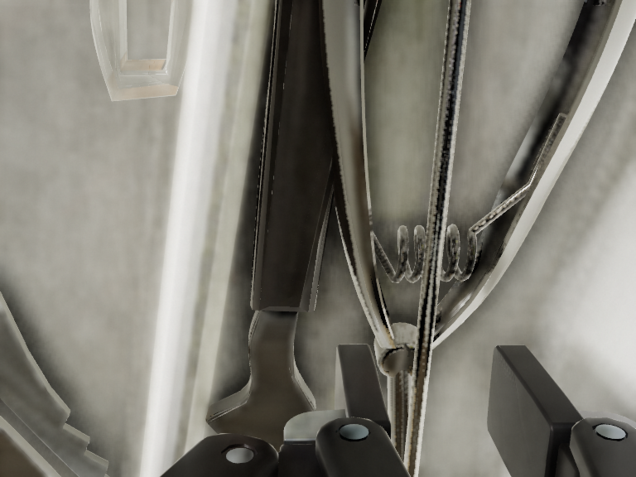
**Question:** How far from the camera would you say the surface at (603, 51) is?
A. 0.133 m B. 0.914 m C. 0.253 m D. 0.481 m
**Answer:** A

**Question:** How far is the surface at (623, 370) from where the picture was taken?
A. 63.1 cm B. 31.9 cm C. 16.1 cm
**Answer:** C

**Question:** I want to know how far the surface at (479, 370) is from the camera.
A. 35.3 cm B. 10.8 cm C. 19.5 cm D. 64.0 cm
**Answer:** C

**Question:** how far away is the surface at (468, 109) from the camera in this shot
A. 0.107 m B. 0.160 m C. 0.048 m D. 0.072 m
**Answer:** B

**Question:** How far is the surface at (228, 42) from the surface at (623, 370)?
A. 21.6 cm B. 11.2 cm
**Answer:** B

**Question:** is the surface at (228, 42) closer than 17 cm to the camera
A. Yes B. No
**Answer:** A

